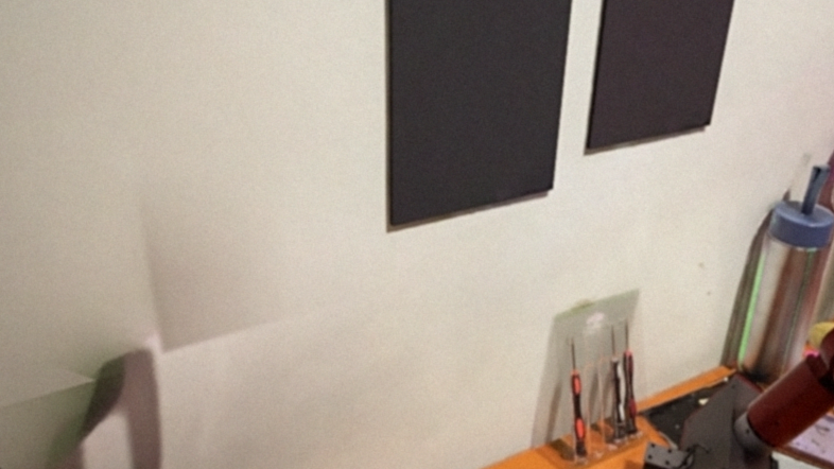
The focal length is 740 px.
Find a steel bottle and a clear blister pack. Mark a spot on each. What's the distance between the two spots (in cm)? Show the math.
Steel bottle: at (783, 316), depth: about 93.7 cm
Clear blister pack: at (613, 387), depth: about 84.4 cm
Offset in the image plane: about 24.0 cm
Depth offset = 93.7 - 84.4 = 9.3 cm
Distance = sqrt(offset in the image plane^2 + depth offset^2) = sqrt(24.0^2 + 9.3^2) = 25.7 cm
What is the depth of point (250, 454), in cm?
64.2
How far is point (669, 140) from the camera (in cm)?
78.0
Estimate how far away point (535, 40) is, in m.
0.625
